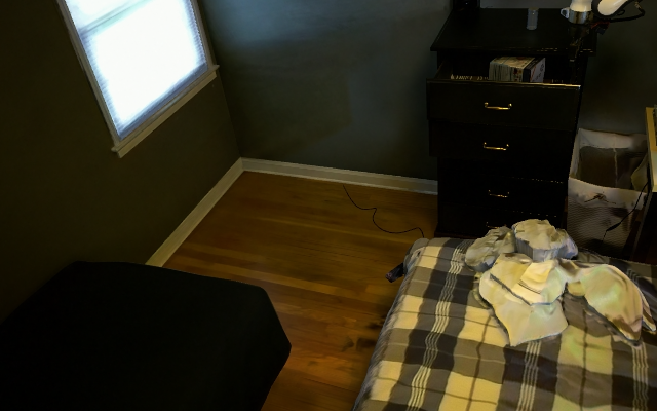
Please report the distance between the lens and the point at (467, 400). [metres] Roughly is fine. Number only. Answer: 1.7
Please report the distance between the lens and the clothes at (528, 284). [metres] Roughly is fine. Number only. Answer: 2.0
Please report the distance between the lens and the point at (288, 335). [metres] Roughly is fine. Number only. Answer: 2.8
